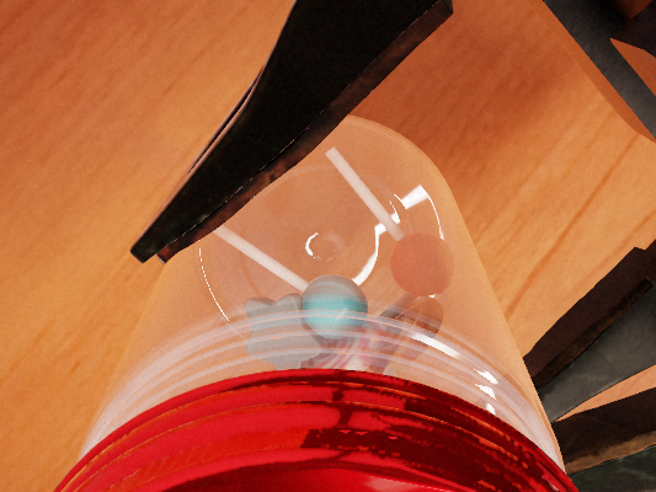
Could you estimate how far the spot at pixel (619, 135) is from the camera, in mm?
about 245 mm
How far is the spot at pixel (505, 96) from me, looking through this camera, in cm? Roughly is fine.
about 25 cm
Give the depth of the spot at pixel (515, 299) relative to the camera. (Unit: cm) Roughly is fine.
about 25 cm
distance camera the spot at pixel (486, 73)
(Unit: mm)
about 246 mm
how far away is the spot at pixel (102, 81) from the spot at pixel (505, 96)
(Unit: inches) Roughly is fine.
about 4 in
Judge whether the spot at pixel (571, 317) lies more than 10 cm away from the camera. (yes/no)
yes
